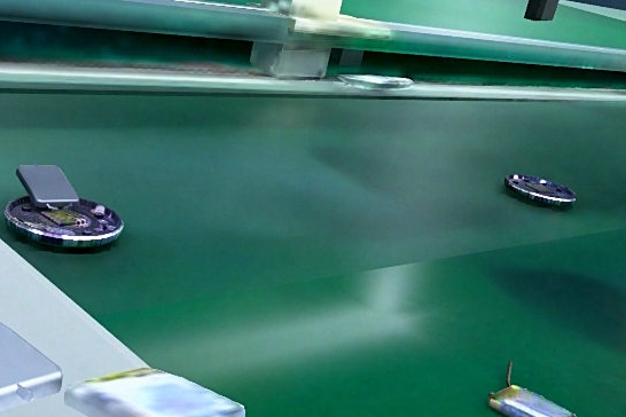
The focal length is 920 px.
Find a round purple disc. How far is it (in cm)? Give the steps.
Pixel: (531, 186)
Edges: (504, 182), (576, 200)
Size in pixels = sqrt((576 - 504)^2 + (200 - 182)^2) = 74 px
Actual size ≈ 4.3 cm
Distance = focal length * actual size / size in pixels = 920 * 4.3 / 74 = 53.5 cm
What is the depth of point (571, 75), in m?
1.211
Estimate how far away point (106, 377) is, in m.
0.143
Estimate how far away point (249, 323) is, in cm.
31.1
